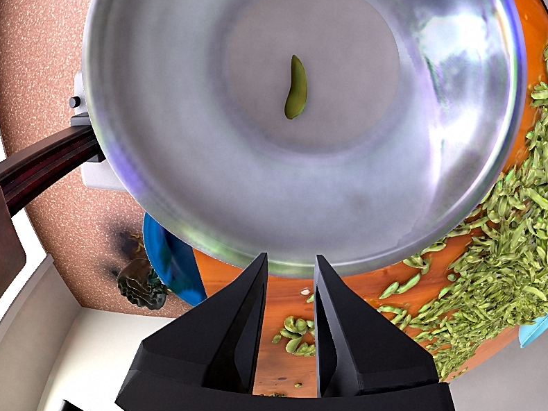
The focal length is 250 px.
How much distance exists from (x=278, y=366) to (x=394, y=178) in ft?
1.181

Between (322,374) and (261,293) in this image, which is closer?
(322,374)

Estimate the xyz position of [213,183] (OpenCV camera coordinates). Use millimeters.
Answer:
(-38, -14, 151)

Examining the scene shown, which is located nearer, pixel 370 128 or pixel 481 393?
pixel 370 128

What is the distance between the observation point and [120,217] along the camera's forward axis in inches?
42.56

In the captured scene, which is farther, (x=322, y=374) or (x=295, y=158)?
(x=295, y=158)

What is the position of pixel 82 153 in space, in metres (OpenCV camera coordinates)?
(-0.569, -0.161, 0.571)

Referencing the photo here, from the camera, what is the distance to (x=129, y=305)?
1429 mm

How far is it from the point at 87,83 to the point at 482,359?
117.7cm

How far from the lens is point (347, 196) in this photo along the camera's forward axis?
0.171m

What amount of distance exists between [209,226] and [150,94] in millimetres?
83

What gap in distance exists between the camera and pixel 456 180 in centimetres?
13.2

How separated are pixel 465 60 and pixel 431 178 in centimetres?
9.1

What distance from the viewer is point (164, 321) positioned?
1.457 m

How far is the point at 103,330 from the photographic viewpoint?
132.2 centimetres

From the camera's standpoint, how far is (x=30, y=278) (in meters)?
0.973

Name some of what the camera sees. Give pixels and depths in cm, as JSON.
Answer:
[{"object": "single green pod", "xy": [296, 99], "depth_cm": 15.6}]

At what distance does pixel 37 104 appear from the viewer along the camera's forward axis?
0.747 metres
